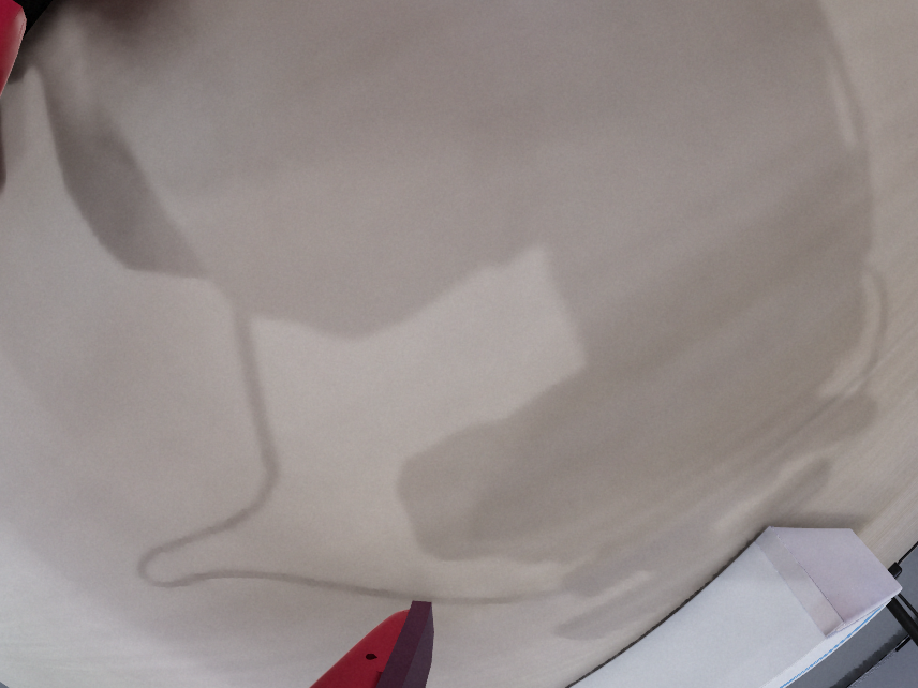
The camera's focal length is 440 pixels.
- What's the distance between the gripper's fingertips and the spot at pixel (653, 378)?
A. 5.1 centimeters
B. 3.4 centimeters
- A
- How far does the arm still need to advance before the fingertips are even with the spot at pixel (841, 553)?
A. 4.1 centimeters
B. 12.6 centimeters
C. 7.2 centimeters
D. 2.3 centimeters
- A
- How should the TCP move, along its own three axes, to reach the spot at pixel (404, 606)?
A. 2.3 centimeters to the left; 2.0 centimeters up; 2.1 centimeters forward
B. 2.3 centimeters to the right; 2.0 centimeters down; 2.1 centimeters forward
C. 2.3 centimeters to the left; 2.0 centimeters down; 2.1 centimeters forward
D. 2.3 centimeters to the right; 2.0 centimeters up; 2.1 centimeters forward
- C
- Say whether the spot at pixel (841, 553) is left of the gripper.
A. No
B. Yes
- A
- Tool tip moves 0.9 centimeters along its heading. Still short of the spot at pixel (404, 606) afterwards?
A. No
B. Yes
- B
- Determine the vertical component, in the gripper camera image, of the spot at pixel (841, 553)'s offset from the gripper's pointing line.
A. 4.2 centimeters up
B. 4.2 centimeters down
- B
